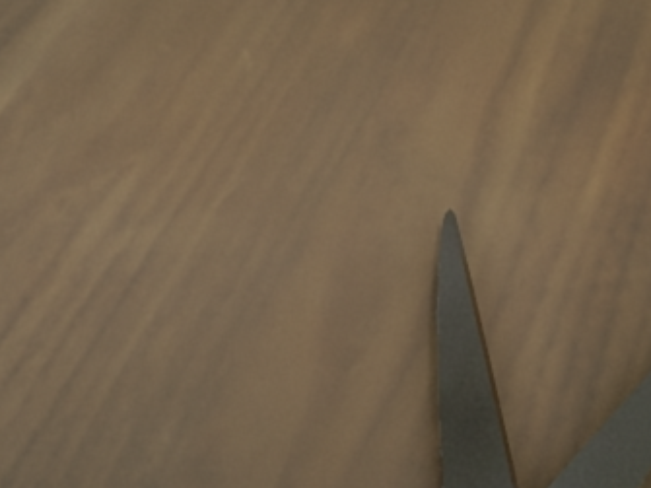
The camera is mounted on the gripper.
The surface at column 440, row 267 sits 34.0 centimetres from the camera.
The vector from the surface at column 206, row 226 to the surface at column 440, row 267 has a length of 5.4 centimetres.
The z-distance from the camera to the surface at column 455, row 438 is 31.4 centimetres.
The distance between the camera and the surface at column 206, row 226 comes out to 35.3 centimetres.
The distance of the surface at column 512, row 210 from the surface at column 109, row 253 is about 9.2 centimetres.
